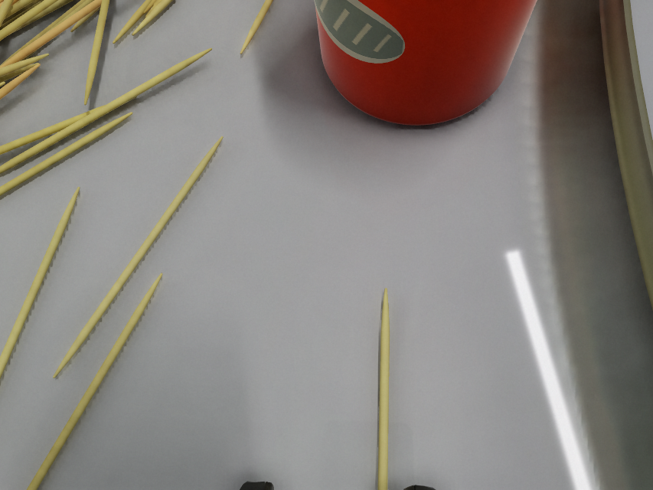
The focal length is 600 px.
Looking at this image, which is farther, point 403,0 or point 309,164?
point 309,164

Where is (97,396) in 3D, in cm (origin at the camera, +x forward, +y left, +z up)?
(11.7, 4.5, -3.0)

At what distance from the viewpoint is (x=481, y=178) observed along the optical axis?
129 mm

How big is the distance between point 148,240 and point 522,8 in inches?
3.32

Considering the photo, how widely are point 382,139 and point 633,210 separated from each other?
53 mm

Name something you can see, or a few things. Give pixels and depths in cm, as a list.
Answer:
- toothpick [385, 377]: 11.3 cm

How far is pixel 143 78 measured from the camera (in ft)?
0.469

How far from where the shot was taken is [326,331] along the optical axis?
119 mm

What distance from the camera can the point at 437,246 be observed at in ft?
0.408

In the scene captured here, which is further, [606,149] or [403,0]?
[606,149]

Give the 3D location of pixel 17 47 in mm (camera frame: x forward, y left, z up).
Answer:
(148, 77, 49)

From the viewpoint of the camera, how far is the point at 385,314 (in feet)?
0.386

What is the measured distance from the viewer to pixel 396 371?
0.380ft

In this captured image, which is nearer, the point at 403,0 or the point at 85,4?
the point at 403,0

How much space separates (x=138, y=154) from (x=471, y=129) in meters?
0.074

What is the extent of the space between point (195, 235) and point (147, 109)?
3.5 centimetres

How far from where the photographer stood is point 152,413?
0.115m

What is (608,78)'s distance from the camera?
4.44 inches
